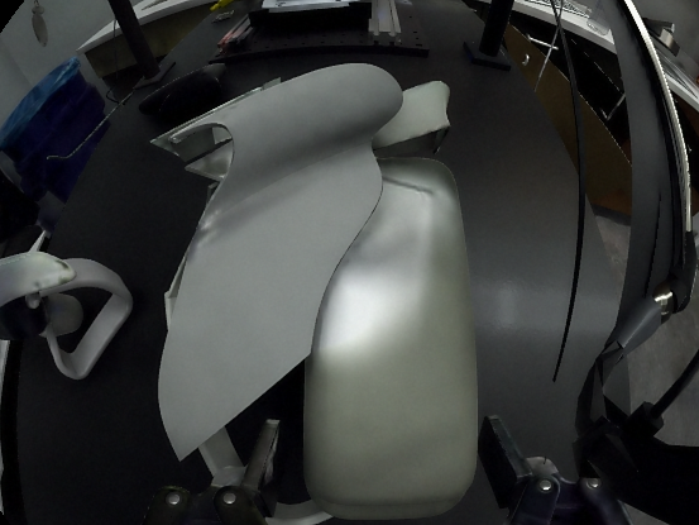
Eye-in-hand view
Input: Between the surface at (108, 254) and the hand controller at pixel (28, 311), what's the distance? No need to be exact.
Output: about 0.11 m
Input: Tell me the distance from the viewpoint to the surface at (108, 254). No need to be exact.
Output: about 0.21 m
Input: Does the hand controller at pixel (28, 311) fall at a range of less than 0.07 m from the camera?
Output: nope
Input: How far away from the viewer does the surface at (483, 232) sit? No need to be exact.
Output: about 0.20 m
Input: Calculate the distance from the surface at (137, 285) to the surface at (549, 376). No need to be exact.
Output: about 0.31 m
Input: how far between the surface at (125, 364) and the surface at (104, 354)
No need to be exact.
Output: about 0.03 m
